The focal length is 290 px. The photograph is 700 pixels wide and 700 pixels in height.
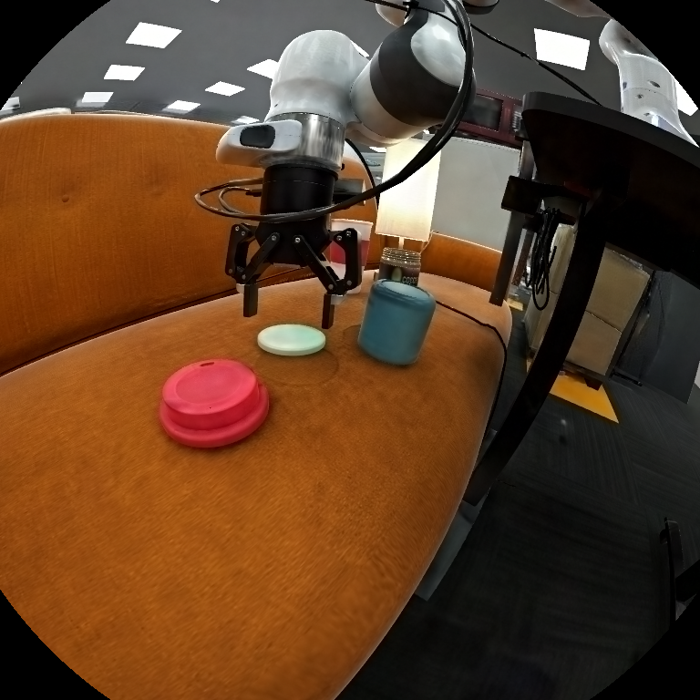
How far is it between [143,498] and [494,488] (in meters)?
0.855

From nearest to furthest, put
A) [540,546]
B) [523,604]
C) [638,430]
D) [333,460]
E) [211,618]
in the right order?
[211,618] → [333,460] → [523,604] → [540,546] → [638,430]

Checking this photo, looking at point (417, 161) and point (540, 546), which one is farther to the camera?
point (540, 546)

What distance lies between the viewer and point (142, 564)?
104 millimetres

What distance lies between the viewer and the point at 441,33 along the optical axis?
0.136 meters

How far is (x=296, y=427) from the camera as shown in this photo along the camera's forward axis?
8.86 inches

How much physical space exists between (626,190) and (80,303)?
0.722 m

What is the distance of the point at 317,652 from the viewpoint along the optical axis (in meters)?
0.099

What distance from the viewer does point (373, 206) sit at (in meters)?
1.061

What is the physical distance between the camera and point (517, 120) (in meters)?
0.854

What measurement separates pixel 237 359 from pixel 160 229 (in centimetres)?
35.4

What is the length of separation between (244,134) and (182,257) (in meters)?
0.376

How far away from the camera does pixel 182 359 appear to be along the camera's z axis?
0.984ft

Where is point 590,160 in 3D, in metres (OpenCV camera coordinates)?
(0.232, -0.183, 0.171)

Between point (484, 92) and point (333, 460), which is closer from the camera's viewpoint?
point (333, 460)

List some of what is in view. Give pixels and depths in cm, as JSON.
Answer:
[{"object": "red lid", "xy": [229, 401], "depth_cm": 19.6}, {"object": "round lid", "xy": [298, 341], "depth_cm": 34.5}, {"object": "blue mug", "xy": [386, 339], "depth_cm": 33.3}]

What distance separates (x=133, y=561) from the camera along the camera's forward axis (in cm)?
10.3

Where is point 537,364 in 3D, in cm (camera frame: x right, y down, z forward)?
(31.6, 2.4, 42.3)
